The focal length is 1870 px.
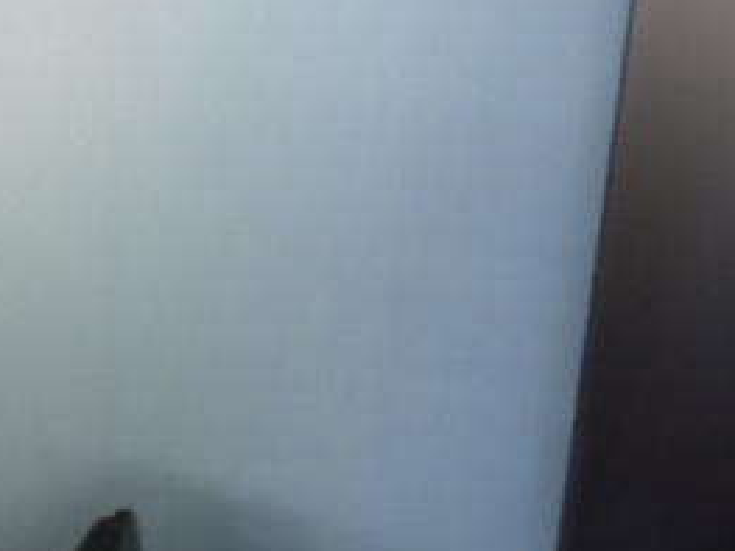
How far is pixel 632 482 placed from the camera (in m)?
0.13

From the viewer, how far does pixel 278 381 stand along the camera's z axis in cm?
13.7

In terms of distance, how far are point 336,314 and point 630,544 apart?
26mm

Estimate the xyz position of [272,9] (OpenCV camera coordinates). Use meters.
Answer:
(-0.007, -0.018, 0.131)

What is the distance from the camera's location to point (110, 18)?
13.4 centimetres

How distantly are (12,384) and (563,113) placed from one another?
0.05 metres

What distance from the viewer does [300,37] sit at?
0.13 meters

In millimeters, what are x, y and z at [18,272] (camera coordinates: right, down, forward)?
(-26, 0, 140)

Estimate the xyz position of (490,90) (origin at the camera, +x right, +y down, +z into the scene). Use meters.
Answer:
(0.008, -0.013, 0.128)

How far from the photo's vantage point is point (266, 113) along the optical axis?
133 millimetres

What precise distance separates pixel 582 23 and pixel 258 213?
27 millimetres

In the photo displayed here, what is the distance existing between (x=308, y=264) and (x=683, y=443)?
0.03m

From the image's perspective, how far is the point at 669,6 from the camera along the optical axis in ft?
0.40

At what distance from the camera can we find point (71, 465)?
0.14 metres

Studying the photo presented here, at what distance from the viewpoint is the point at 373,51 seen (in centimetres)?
13.0

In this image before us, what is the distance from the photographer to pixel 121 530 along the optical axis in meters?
0.13

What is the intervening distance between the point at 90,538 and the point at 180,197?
25 mm
